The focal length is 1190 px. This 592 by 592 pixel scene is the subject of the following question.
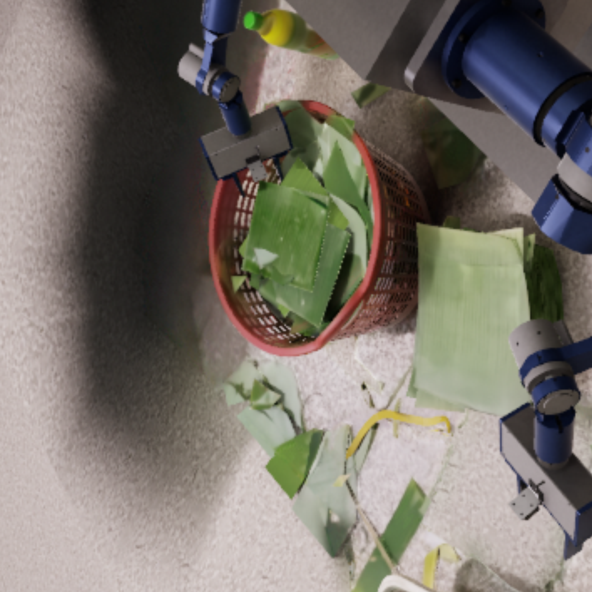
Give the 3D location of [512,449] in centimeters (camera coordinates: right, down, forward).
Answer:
(26.2, 18.5, 142.9)

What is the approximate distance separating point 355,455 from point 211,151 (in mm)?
650

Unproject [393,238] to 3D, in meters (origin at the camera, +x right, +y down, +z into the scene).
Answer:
(0.167, -0.098, 2.023)

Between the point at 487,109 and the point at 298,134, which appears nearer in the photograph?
the point at 487,109

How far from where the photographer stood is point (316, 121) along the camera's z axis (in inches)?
82.59

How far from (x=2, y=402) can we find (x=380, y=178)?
1.681m

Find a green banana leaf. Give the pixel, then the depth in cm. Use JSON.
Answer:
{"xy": [310, 183], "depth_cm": 217.6}

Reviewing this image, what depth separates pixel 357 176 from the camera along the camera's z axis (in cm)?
204.0

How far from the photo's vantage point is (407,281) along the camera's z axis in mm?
2105

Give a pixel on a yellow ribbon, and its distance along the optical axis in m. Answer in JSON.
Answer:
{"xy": [402, 417], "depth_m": 2.191}

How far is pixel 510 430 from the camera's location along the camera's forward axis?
1.408 metres

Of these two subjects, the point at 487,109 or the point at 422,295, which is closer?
the point at 487,109

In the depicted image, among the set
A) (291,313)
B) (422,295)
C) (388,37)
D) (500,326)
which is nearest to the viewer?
(388,37)

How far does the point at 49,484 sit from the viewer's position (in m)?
3.106

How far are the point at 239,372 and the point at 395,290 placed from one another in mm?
563

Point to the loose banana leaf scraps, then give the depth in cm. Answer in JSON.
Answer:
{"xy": [298, 454], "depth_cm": 236.8}

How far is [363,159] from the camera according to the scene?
198.8 cm

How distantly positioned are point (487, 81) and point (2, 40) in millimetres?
2543

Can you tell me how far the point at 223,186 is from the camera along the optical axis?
7.452ft

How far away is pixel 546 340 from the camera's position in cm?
128.8
